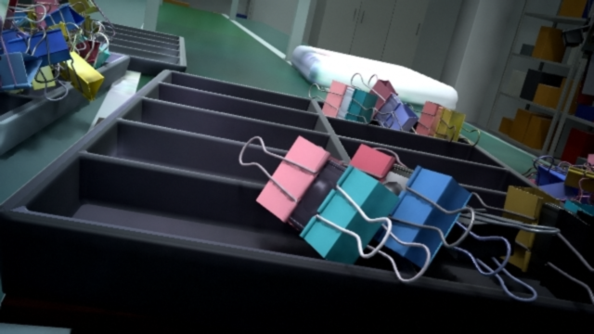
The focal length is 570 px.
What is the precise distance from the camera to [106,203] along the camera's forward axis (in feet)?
1.307

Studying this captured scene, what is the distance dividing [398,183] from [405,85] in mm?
1203

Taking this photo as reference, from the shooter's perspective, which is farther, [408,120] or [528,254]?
[408,120]

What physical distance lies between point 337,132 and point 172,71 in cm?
26.0

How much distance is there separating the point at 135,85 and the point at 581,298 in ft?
2.641

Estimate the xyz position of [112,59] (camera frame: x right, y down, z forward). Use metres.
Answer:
(-0.333, -0.193, 1.033)

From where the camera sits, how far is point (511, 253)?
359 mm

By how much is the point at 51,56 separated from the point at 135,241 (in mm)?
360

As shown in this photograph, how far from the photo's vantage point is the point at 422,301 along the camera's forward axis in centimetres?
31.4

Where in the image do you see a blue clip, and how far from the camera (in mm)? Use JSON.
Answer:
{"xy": [560, 192], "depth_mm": 656}

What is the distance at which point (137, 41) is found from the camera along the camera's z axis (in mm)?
1421

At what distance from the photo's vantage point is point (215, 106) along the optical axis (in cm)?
72.7

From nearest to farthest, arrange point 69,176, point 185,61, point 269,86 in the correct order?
point 69,176
point 185,61
point 269,86

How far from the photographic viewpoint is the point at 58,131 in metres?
0.639

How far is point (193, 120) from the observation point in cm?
61.7

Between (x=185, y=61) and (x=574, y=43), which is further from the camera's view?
(x=185, y=61)

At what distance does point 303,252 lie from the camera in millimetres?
396

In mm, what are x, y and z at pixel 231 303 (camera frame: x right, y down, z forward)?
(-35, 74, 309)
